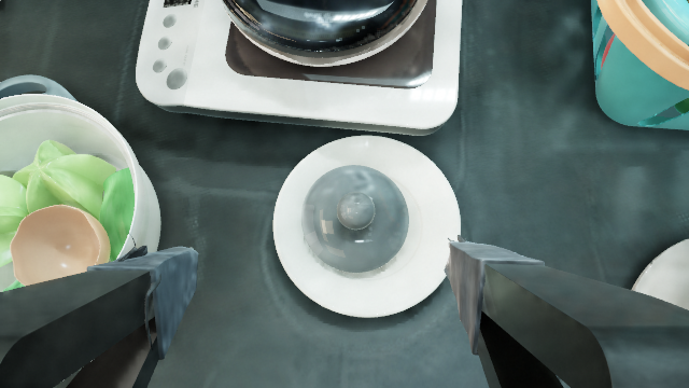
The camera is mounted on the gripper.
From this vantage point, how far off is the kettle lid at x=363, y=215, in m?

0.285

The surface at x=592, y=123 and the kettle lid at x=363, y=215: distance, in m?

0.152

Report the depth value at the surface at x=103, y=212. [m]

0.294

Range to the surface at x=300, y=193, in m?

0.314

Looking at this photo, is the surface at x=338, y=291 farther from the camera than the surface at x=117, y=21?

no

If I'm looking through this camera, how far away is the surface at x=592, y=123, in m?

0.333

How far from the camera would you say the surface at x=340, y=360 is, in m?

0.294

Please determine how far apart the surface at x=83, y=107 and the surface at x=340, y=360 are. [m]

0.180

